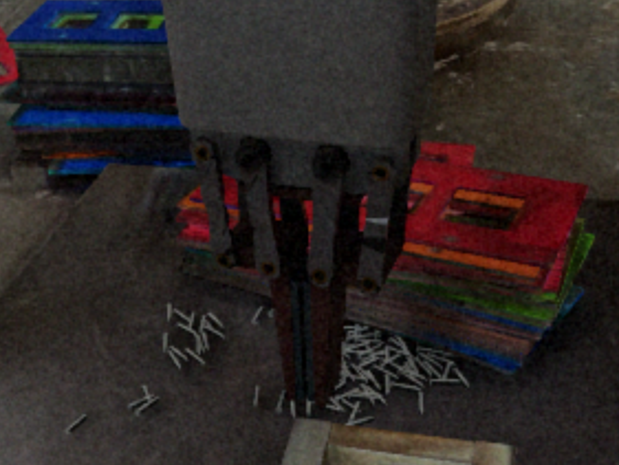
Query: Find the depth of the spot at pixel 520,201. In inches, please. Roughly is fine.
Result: 20
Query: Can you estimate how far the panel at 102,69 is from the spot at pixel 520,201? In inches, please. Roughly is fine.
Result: 13
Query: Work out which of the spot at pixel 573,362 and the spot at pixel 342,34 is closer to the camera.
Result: spot at pixel 342,34
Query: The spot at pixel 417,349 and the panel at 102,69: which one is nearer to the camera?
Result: spot at pixel 417,349
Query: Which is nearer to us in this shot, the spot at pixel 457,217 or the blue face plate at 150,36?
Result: spot at pixel 457,217
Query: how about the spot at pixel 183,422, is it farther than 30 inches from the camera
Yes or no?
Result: no
